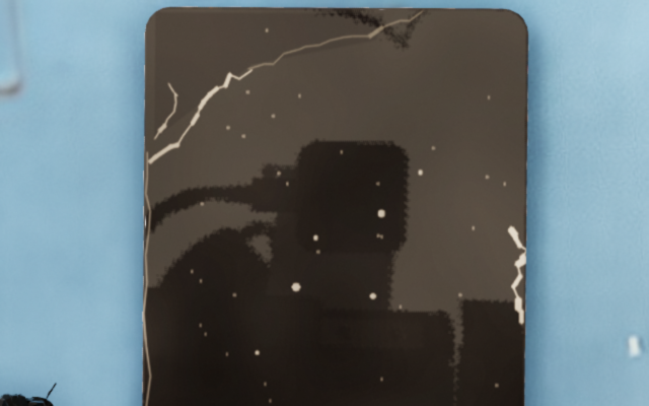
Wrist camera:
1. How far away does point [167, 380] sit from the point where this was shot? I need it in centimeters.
about 10.3cm
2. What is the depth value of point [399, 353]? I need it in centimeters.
about 10.2cm
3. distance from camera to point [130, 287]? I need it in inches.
about 4.4in
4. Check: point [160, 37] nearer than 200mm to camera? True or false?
true
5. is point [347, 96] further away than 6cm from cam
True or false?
true
